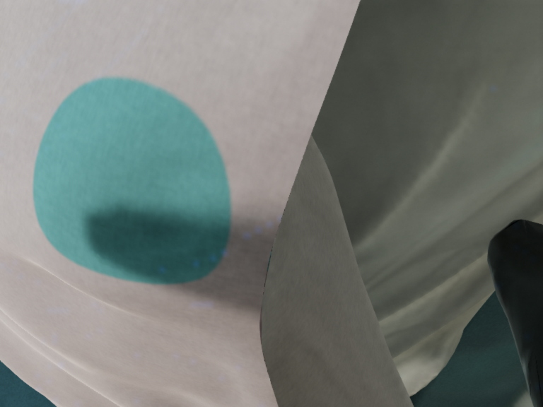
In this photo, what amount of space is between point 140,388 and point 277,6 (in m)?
0.140

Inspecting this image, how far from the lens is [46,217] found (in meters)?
0.114

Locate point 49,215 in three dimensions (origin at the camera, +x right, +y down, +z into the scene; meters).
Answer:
(-0.039, 0.002, 0.113)

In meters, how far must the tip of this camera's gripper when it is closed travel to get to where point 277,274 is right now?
0.014

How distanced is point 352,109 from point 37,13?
8.89 inches

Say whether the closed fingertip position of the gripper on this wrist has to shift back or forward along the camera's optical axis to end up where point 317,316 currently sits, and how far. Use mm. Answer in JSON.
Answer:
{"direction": "forward", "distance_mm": 43}

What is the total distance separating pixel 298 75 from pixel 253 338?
5.9 cm

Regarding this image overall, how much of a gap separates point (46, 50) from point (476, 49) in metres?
0.240

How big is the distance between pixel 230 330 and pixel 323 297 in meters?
0.033

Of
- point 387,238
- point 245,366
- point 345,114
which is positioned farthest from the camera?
point 387,238

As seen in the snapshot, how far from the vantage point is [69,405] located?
0.297 m

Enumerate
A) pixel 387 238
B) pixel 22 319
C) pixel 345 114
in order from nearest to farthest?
pixel 22 319
pixel 345 114
pixel 387 238

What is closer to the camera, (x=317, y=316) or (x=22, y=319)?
(x=317, y=316)

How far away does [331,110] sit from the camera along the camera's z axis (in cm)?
32.5

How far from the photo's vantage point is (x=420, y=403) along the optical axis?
0.795 meters

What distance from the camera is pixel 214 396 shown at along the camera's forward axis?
0.162 m

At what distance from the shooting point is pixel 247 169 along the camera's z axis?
88mm

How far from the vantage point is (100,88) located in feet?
0.326

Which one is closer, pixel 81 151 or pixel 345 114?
pixel 81 151

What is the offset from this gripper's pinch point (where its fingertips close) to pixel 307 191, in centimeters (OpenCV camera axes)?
(1.3, -1.0, 3.2)

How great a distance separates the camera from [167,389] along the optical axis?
175mm

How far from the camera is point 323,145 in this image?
0.344 m

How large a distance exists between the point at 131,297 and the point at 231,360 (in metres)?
0.027

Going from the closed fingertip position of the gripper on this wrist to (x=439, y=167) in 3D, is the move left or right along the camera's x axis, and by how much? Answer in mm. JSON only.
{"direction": "right", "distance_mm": 103}

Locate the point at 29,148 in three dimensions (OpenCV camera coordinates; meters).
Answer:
(-0.043, -0.010, 0.113)

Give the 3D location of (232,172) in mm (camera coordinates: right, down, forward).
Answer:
(-5, -4, 90)

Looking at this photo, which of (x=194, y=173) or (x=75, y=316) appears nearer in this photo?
(x=194, y=173)
